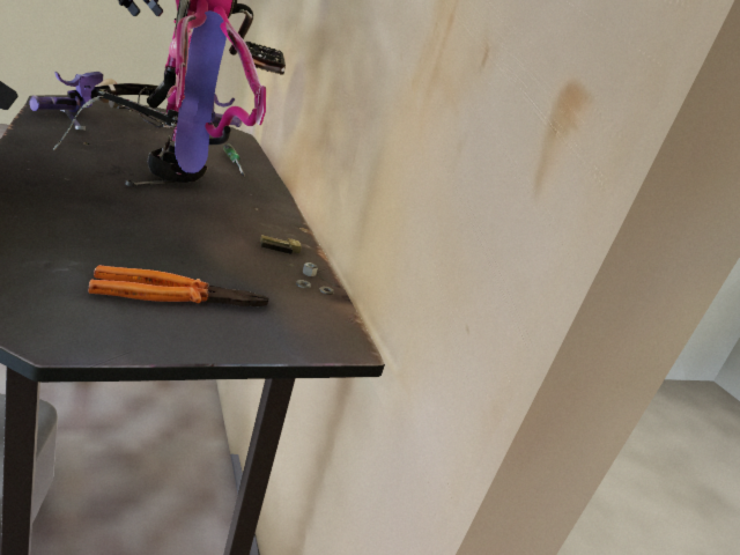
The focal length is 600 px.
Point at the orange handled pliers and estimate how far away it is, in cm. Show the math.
Position in the image: (130, 287)
Edge pixels: (92, 279), (265, 296)
Apparent size = sqrt((265 - 92)^2 + (296 - 279)^2) = 174 px
Real size ≈ 22.2 cm
Distance from the camera = focal length * real size / apparent size = 600 * 22.2 / 174 = 76.6 cm
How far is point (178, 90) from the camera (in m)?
0.84
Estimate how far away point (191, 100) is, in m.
1.07
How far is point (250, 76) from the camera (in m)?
0.94
